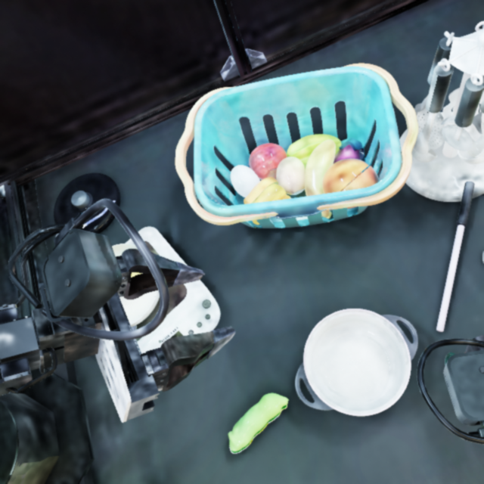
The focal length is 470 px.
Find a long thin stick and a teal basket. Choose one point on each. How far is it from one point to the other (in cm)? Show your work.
Long thin stick: at (461, 213), depth ≈ 58.7 cm
Teal basket: at (300, 93), depth ≈ 60.2 cm
Gap in the image plane ≈ 25.4 cm
Depth gap = 60.2 - 58.7 = 1.5 cm
Straight-line distance = √(gap in the image plane² + depth gap²) = √(25.4² + 1.5²) = 25.4 cm
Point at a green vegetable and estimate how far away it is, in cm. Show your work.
Position in the image: (259, 418)
Edge pixels: (230, 446), (281, 395)
Apparent span = √((281 - 230)² + (446 - 395)²) = 72 px
True span ≈ 8.2 cm
Depth = focal length × true span / apparent span = 470 × 8.2 / 72 = 53.5 cm
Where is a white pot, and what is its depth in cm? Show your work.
Position in the image: (377, 371)
Edge pixels: (304, 352), (410, 372)
Apparent span = √((410 - 304)² + (372 - 352)²) = 108 px
True span ≈ 11.6 cm
Depth = focal length × true span / apparent span = 470 × 11.6 / 108 = 50.5 cm
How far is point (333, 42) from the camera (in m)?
0.752
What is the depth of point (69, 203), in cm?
73.9
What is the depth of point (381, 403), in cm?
53.6
